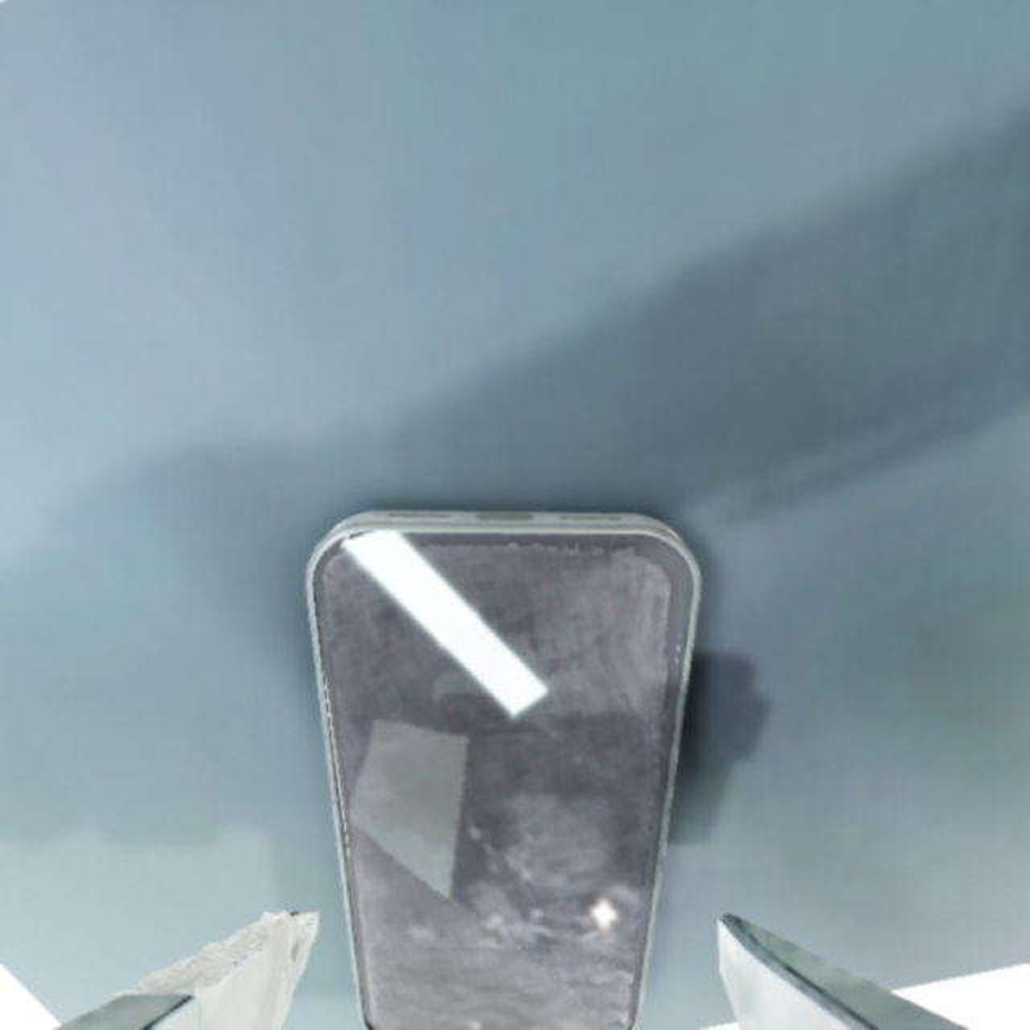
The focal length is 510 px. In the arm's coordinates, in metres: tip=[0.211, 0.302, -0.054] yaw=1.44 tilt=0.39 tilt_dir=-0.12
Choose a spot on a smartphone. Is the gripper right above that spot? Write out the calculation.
Smartphone: pixel (501, 868)
Where the gripper would land: (512, 855)
Gap right in the image ≈ -0.003 m
Gap up in the image ≈ -0.004 m
Image right, in the arm's axes = (cos(yaw), sin(yaw)) = (cos(1.44), sin(1.44)) = (0.130, 0.991)
Image up, in the arm's axes = (-sin(yaw), cos(yaw)) = (-0.991, 0.130)
Move = gap right × image right + gap up × image up = -0.003 × (0.130, 0.991) + (-0.004) × (-0.991, 0.130) = (0.004, -0.003) m
Target = tip + move = (0.211, 0.302) + (0.004, -0.003) = (0.215, 0.299) m
Distance to move = √(0.004² + (-0.003)²) = 0.005 m
Lined up (within 0.02 m)? 0.005 < 0.02, so yes
